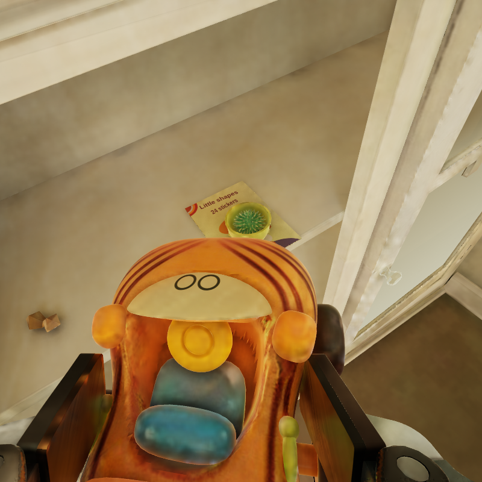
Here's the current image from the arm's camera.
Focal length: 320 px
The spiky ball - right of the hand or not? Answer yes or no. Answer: yes
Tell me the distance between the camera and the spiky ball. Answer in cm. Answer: 42.0 centimeters
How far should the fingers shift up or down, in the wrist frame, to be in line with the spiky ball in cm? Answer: 0.5 centimeters up
